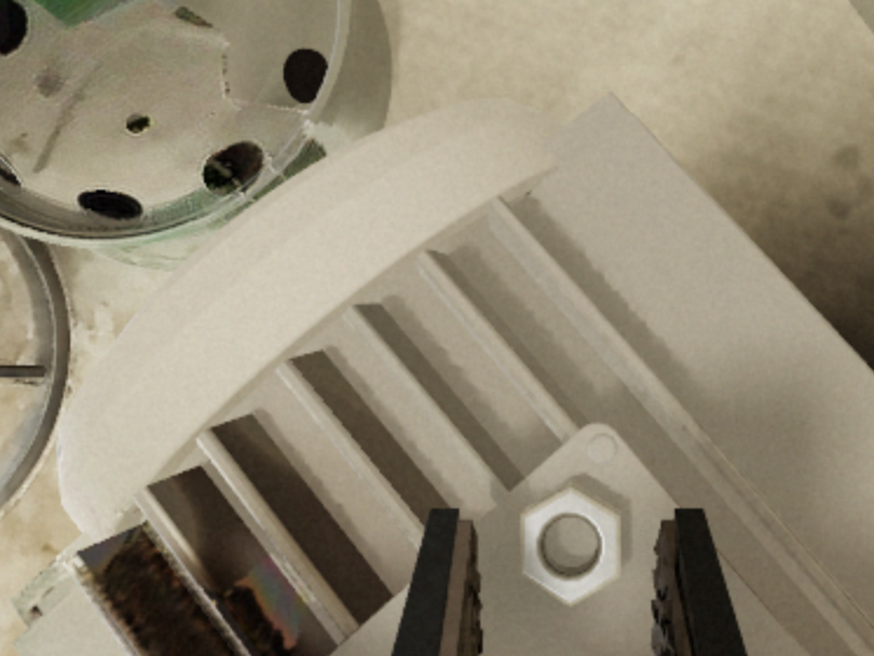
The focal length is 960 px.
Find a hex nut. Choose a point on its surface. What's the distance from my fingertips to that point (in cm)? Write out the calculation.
Where the fingertips would meet: pixel (566, 582), depth ≈ 14.2 cm
Hex nut: pixel (601, 521), depth ≈ 15.0 cm
Forward = object depth − fingertip depth = 15.0 − 14.2 = 0.8 cm
Right of the fingertips ≈ 0.6 cm
Down from the fingertips ≈ -0.6 cm
Distance = √(forward² + right² + down²) = √(0.8² + 0.6² + (-0.6)²) = 1.2 cm
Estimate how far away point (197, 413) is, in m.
0.181
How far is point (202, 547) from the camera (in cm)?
17.1
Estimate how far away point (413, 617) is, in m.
0.119
